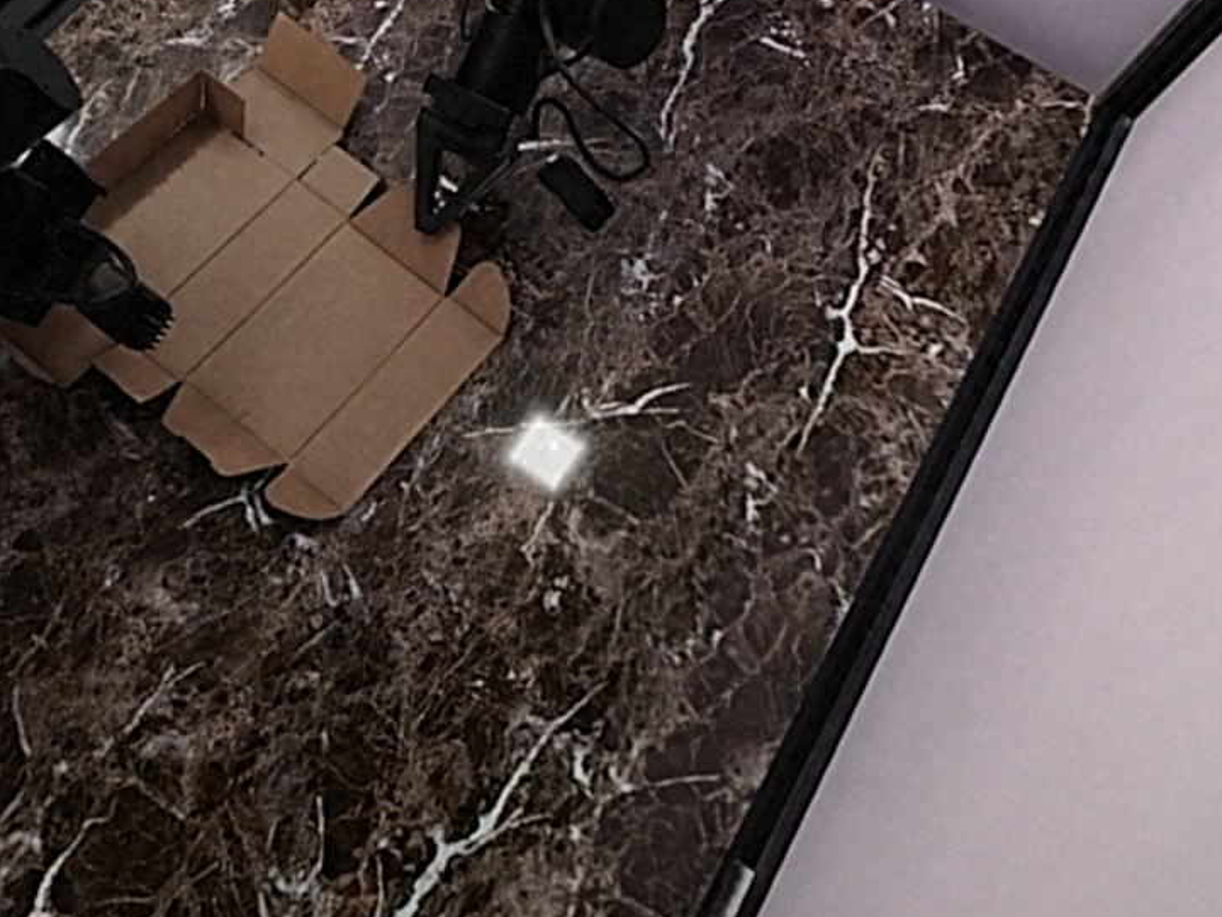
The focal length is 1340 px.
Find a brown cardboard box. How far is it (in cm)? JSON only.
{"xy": [365, 352], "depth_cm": 92.2}
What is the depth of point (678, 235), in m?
1.007
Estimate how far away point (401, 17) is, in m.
1.056
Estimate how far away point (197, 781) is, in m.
0.787
